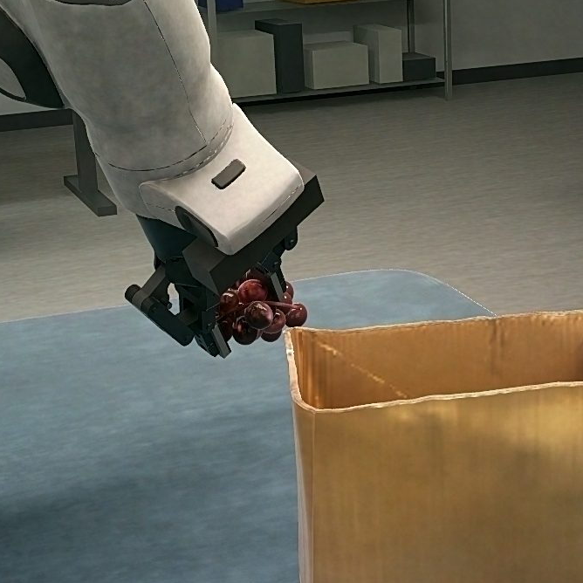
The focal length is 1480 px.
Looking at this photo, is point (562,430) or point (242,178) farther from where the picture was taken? Point (242,178)
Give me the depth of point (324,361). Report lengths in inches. 33.4 inches
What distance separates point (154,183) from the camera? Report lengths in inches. 34.0 inches
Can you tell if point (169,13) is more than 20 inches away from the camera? Yes
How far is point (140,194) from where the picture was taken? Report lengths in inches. 34.6 inches
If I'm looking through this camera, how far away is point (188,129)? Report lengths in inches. 33.4 inches
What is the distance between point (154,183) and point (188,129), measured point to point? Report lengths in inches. 1.6 inches
